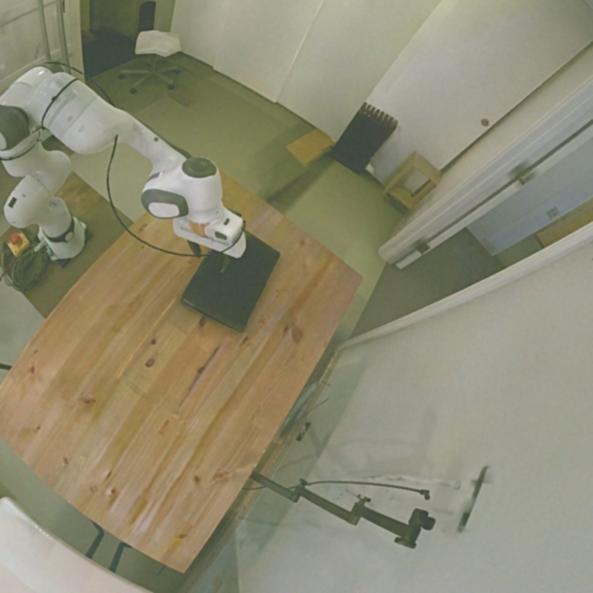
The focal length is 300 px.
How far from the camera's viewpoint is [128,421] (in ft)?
2.128

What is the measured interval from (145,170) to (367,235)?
170.1cm

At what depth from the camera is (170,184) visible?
527mm

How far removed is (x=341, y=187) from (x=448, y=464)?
2174 millimetres

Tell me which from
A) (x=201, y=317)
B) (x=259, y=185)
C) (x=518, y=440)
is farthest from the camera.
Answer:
(x=259, y=185)

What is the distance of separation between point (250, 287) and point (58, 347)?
60.2 cm

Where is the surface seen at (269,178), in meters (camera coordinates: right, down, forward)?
(-0.195, -0.864, 2.047)

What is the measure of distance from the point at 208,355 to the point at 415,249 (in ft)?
5.563

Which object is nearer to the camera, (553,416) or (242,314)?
(553,416)

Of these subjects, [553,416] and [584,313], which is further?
[584,313]

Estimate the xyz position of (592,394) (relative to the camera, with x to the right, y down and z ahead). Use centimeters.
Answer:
(52.2, 17.4, 31.2)

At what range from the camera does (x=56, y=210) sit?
659 mm

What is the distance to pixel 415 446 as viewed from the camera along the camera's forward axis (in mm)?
662

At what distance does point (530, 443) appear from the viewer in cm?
38.0

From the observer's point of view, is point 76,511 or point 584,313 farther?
point 76,511

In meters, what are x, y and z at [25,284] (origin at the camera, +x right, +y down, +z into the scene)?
(-0.936, -0.041, 0.719)

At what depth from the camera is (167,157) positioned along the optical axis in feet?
1.870

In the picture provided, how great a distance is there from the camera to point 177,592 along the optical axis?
92.6 cm

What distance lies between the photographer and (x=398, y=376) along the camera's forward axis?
968 millimetres

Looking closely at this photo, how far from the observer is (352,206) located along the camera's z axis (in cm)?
225.6

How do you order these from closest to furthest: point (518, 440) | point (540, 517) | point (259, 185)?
point (540, 517)
point (518, 440)
point (259, 185)

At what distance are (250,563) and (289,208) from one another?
204.8cm

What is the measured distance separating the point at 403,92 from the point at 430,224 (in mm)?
1078
